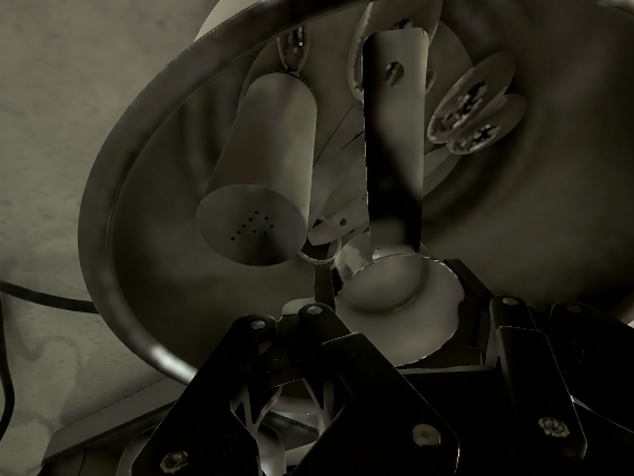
From where the picture was taken, the metal scoop located at x=403, y=315 is about 177 mm away.
Measured point to point, pixel x=605, y=121 and the metal cylinder located at x=253, y=170 are 116 mm apart.
Relative to the camera, pixel x=291, y=265 sits at a depth of 217 mm.
The distance from the camera to pixel x=561, y=29 is 119 mm.
The metal cylinder located at x=253, y=170 is at a depth of 104 mm.
The distance from the camera to pixel x=311, y=280 is 215 mm.
Of pixel x=605, y=121 and pixel x=360, y=157, the more distant from the viewpoint is pixel x=360, y=157.
